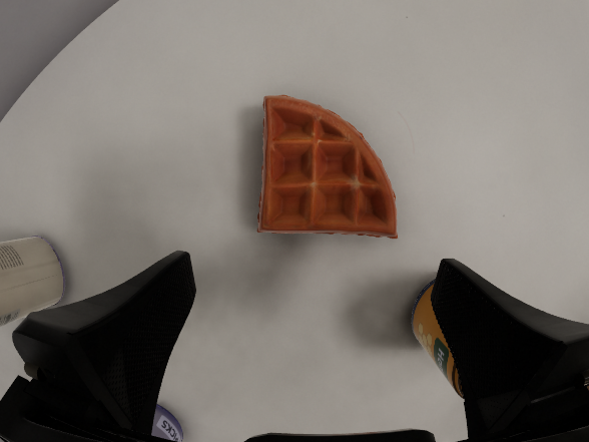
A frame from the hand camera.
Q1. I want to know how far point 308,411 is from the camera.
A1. About 22.7 centimetres

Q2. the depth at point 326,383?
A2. About 22.4 centimetres

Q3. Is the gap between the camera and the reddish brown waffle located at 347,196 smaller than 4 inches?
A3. Nope

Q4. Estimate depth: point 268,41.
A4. About 19.6 centimetres

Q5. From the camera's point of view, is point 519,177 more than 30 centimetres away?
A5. Nope

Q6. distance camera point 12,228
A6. About 21.7 centimetres

